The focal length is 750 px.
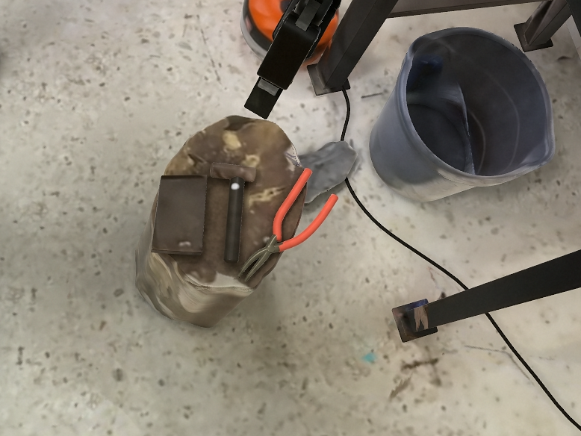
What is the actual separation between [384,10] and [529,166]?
37.7cm

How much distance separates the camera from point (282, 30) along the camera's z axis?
0.54 metres

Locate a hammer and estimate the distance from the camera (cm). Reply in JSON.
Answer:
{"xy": [234, 250], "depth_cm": 101.7}

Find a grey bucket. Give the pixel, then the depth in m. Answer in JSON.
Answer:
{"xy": [432, 136], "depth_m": 1.619}

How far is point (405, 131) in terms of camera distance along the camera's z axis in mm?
1328

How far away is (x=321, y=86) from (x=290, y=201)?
57.5cm

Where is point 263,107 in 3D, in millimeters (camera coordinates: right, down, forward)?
(-22, -92, 624)

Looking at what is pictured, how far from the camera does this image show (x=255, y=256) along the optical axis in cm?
103.3

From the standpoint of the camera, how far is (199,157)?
106.0cm

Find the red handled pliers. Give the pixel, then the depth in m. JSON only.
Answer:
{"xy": [262, 256], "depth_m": 1.036}

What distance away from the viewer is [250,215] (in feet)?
3.47

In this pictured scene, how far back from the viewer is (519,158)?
4.757 feet

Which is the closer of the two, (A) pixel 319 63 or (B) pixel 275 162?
(B) pixel 275 162

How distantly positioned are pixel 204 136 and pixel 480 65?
2.171ft

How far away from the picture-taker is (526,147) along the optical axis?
143.9cm

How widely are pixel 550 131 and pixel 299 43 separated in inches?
37.79

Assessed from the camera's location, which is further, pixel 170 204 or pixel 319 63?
pixel 319 63

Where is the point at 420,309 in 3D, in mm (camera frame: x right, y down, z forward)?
(245, 172, 1430)

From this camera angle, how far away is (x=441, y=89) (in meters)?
1.57

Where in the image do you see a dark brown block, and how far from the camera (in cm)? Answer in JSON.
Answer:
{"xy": [172, 238], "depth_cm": 100.1}

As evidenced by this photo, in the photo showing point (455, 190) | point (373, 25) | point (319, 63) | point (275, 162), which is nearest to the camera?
point (275, 162)
